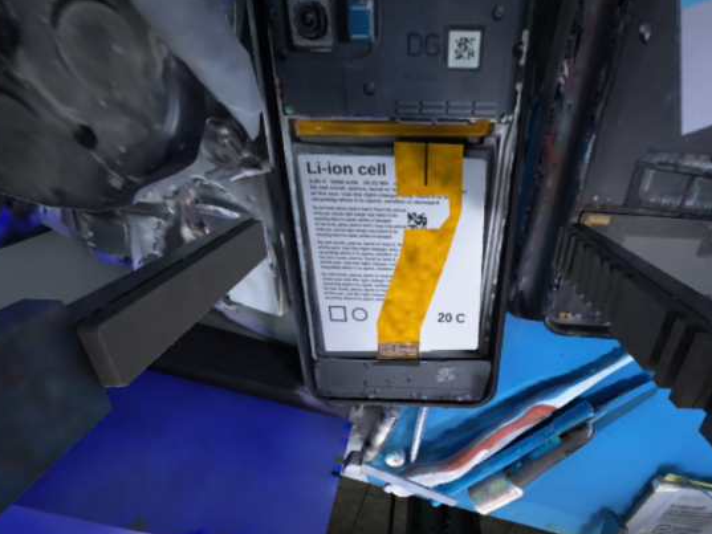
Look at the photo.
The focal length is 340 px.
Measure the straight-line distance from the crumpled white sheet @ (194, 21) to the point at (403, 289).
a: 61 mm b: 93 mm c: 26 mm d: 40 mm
b
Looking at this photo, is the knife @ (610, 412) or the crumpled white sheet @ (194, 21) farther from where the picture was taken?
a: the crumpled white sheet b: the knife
b
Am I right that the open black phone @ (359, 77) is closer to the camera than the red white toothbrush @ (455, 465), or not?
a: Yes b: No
a
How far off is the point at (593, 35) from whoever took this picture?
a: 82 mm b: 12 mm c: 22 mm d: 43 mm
a
